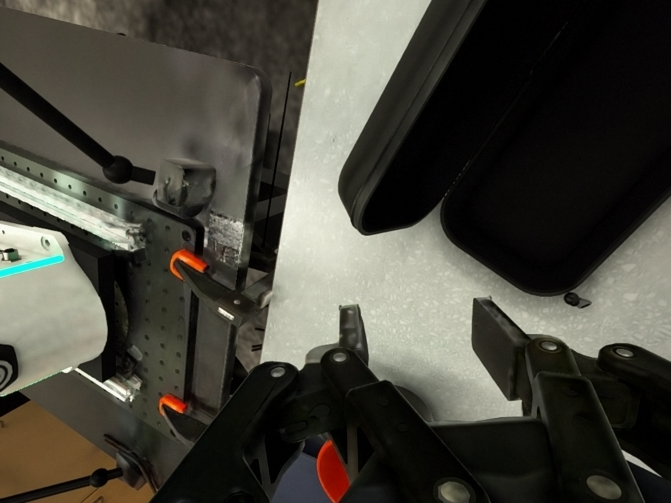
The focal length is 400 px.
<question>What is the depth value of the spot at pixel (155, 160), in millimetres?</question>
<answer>418 millimetres</answer>
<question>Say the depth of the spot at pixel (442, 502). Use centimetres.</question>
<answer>6.7 centimetres</answer>
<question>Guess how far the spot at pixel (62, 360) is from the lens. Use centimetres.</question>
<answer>42.9 centimetres</answer>
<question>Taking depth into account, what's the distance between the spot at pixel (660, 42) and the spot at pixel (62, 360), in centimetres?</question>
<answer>57.0 centimetres</answer>
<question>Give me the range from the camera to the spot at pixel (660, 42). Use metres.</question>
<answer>0.233 metres</answer>
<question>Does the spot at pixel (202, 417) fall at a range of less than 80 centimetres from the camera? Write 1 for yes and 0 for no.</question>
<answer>1</answer>
